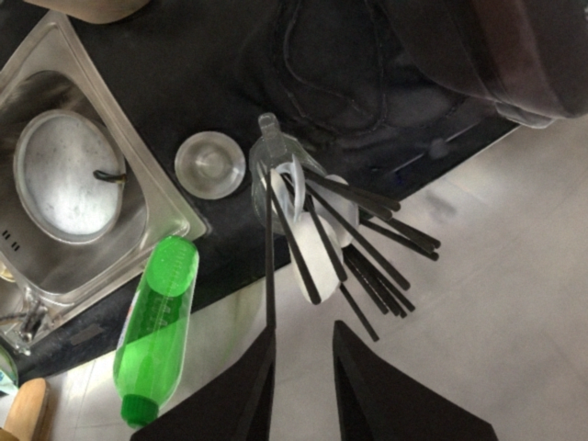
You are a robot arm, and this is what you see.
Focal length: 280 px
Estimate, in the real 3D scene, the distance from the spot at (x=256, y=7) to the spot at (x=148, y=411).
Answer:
~42.8 cm
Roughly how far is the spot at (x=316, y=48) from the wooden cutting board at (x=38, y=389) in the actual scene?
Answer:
~81.5 cm
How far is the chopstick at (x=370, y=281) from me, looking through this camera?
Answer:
~18.1 cm
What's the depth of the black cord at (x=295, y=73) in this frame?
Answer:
~28.3 cm
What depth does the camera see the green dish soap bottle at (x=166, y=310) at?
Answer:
~24.8 cm
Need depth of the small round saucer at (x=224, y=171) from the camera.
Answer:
~33.6 cm
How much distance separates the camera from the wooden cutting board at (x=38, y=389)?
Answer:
~32.9 cm
